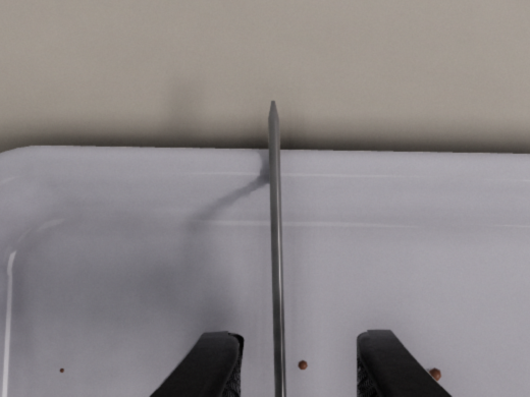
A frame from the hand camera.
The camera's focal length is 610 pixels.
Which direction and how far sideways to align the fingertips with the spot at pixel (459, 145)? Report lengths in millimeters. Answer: Right: 41 millimeters
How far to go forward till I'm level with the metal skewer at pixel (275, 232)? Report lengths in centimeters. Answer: 2.1 centimeters
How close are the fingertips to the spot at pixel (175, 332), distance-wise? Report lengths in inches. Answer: 1.7 inches
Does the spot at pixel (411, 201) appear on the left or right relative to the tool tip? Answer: Right
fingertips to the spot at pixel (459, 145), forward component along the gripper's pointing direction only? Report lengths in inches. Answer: 1.8 inches
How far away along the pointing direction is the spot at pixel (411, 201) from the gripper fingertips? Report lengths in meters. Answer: 0.032 meters
